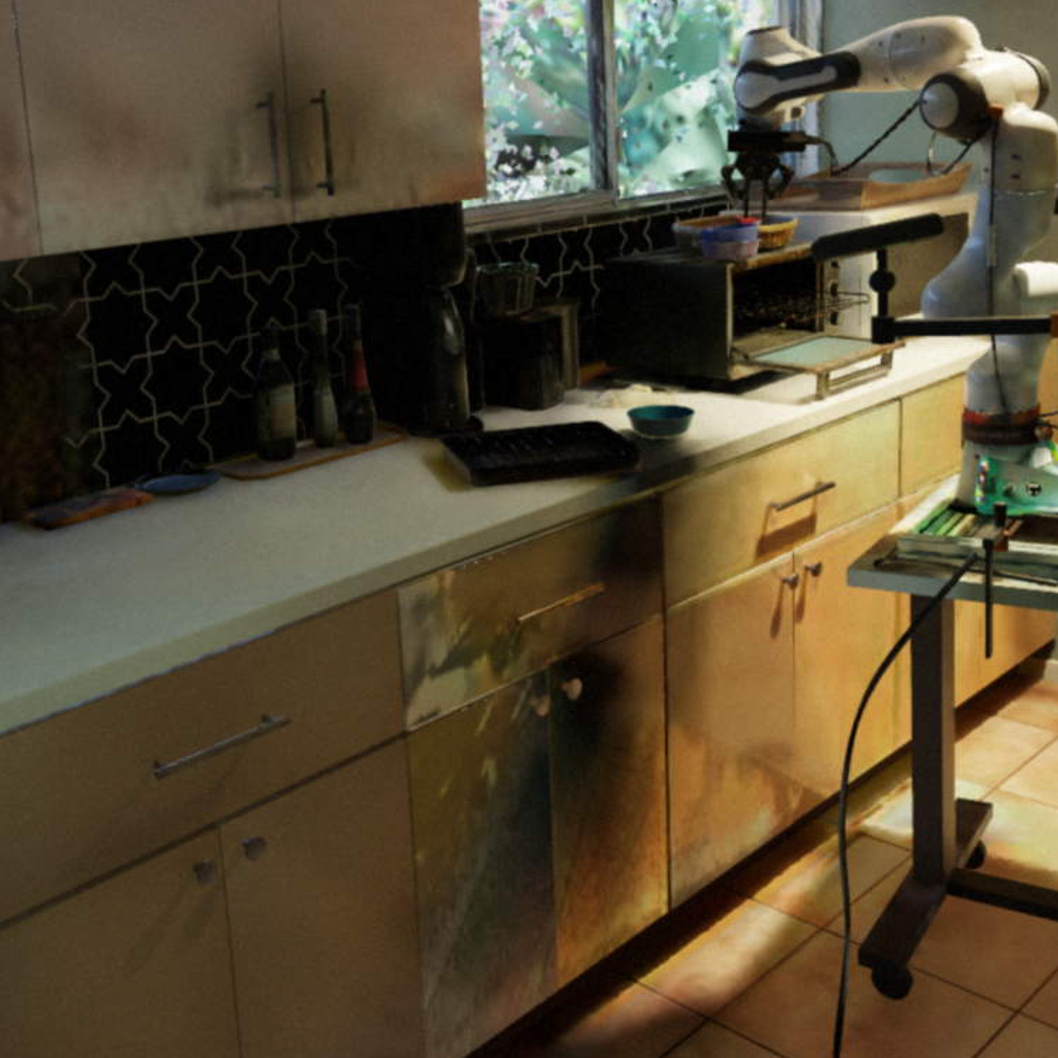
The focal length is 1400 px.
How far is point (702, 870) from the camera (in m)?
2.503
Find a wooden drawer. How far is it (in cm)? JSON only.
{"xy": [735, 507], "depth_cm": 243.1}
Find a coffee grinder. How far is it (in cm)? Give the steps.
Position in the image: (518, 343)
Edges: (515, 263), (521, 409)
Size in pixels = sqrt((521 - 515)^2 + (409 - 263)^2) = 146 px
Real size: about 30.4 cm
Distance = focal length * real size / size in pixels = 1400 * 30.4 / 146 = 291.5 cm
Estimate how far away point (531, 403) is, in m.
2.708
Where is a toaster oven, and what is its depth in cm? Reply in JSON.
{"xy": [663, 307], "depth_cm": 281.6}
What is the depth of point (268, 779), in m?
1.770
